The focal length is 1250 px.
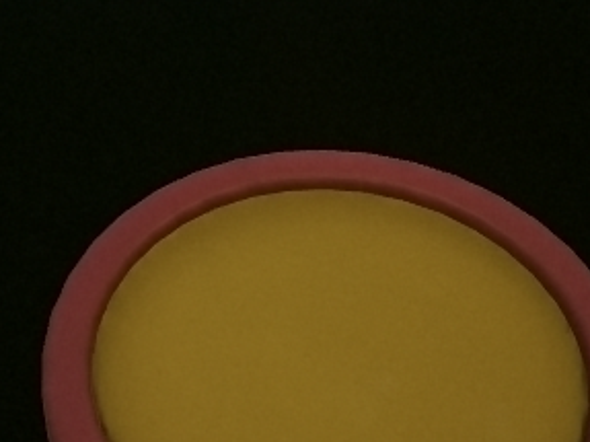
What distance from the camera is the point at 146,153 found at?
0.816ft

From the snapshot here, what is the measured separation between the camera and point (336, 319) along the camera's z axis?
0.389ft

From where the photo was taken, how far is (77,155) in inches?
9.70

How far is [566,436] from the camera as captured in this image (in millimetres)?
111

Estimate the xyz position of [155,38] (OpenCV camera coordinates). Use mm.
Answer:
(-31, -40, 273)

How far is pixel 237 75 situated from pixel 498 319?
0.156 meters

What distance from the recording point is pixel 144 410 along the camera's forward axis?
110 mm

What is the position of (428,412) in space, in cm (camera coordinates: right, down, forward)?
(1.2, 1.7, 11.2)

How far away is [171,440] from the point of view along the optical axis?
10.8cm

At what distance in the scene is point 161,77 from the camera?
0.868 feet

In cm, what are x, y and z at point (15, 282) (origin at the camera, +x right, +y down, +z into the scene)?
(-5.0, 1.1, 22.3)

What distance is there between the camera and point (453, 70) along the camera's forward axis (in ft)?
0.903

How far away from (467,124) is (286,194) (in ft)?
0.461

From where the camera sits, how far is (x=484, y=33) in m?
0.285
